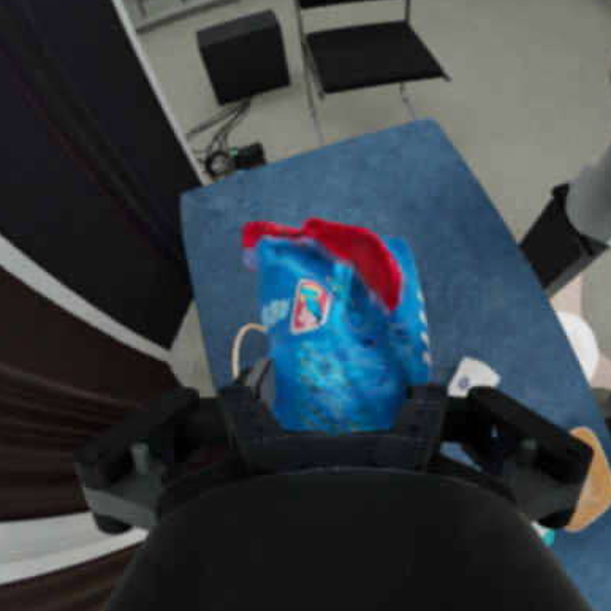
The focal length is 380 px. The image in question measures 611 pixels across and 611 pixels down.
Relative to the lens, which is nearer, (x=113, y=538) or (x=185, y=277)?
(x=113, y=538)

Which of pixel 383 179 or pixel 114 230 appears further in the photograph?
pixel 114 230

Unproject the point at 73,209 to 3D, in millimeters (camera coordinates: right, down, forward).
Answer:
(-482, -174, 655)

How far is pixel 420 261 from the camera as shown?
0.653 m

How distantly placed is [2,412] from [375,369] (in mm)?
461

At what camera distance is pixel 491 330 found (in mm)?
595

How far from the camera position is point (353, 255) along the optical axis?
149 millimetres

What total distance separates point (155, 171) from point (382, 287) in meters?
0.889

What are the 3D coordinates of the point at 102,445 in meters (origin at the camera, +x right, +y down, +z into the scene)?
(-0.055, 0.041, 0.089)

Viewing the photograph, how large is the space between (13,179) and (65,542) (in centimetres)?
56.3

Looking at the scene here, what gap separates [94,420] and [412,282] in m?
0.604

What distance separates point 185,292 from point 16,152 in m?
0.759

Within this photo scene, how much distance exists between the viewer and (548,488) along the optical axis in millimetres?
75

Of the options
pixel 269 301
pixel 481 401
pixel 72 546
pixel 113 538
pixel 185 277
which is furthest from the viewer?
pixel 185 277

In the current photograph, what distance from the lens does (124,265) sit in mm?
870

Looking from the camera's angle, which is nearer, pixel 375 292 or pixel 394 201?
pixel 375 292

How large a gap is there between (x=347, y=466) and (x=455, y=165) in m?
0.769

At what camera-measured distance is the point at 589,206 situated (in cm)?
55.7

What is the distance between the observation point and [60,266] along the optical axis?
675 mm

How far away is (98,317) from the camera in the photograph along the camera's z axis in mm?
822

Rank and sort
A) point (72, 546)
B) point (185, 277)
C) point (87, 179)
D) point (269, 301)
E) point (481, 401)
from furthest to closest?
point (185, 277)
point (87, 179)
point (72, 546)
point (269, 301)
point (481, 401)

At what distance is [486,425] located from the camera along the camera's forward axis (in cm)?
12.0

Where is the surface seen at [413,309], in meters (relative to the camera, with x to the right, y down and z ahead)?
(0.042, 0.002, 0.142)
